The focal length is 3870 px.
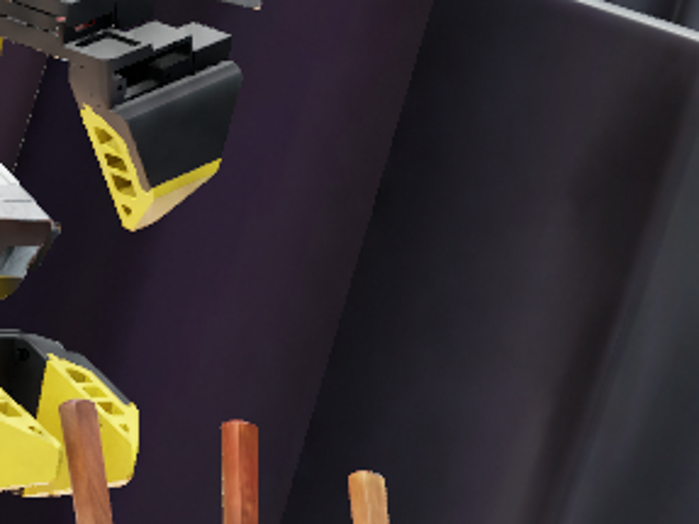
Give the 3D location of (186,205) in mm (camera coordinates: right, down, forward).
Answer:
(-127, -44, 3013)

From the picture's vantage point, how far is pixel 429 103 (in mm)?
3232

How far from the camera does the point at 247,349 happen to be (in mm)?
3001

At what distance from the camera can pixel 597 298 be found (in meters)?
3.102

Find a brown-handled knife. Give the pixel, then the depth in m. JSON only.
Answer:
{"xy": [235, 520], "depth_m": 1.609}

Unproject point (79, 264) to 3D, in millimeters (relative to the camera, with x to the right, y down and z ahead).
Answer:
(-216, 2, 3085)

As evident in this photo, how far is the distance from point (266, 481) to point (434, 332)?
0.273 m

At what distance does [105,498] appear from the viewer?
1.549 metres

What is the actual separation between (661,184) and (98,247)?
0.449m

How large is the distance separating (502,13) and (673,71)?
181 mm

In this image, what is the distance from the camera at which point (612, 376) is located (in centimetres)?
309.6

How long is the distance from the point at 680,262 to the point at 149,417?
1.475 feet

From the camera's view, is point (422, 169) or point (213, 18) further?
point (422, 169)

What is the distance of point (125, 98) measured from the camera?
1.383 meters

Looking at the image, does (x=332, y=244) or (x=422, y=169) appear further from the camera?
(x=422, y=169)

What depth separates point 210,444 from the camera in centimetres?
300.7

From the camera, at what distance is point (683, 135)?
10.082 feet
